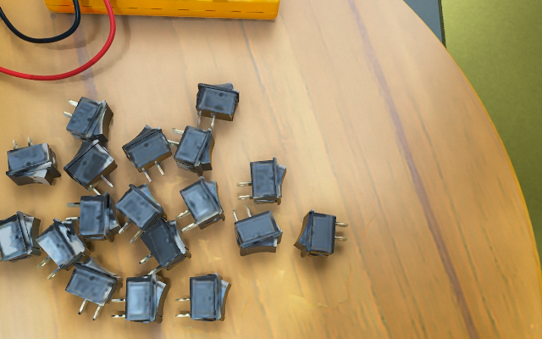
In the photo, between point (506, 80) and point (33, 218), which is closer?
point (33, 218)

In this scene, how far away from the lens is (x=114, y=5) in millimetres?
299

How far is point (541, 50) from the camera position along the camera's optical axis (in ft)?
2.152

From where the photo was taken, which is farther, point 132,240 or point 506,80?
point 506,80

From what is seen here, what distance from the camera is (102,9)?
0.992 ft

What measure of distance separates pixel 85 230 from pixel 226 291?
0.070m

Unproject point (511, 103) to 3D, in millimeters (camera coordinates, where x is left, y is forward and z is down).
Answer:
(-264, 630, -72)

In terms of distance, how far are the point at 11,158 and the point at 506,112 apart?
523 millimetres

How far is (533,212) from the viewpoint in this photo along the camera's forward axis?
1.938ft

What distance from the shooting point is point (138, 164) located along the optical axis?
274mm

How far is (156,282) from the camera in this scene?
10.07 inches

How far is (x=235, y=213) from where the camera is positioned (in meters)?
0.275

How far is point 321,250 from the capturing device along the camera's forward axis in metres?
0.268

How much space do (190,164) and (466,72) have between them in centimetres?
45.4

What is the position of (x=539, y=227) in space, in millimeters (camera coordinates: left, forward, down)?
(-274, 586, 59)

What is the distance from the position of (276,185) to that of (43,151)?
0.112m

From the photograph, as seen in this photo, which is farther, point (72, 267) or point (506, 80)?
point (506, 80)
